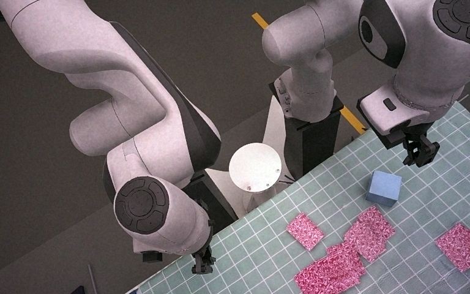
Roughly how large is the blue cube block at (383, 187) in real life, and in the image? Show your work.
True span ≈ 9.2 cm
Opposite edges: (379, 204), (388, 173)
Span in pixels = √((388 − 379)² + (204 − 173)²) = 32 px
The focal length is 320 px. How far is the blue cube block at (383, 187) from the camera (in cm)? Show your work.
Depth = focal length × true span ÷ span in pixels = 320 × 9.2 ÷ 32 = 92.0 cm
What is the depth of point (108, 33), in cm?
45.6
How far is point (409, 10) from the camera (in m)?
0.40
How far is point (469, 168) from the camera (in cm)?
89.9
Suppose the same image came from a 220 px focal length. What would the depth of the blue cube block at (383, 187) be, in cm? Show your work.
Depth = focal length × true span ÷ span in pixels = 220 × 9.2 ÷ 32 = 63.2 cm
